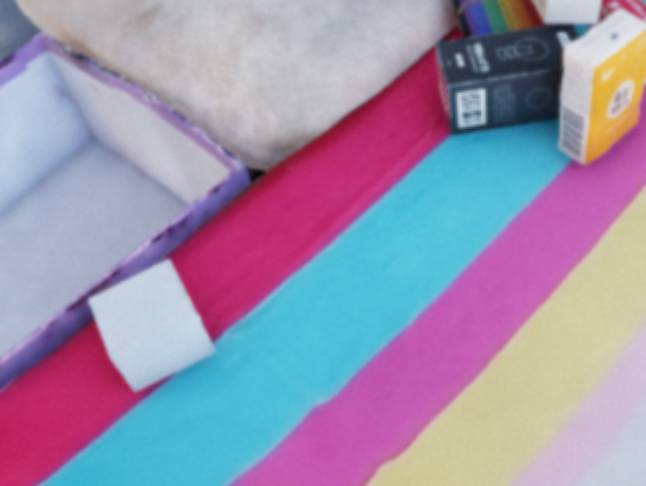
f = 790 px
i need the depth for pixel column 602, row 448 0.320 m or so.
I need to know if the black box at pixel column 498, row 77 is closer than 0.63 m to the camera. Yes.
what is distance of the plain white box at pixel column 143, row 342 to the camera 0.351 m, roughly.
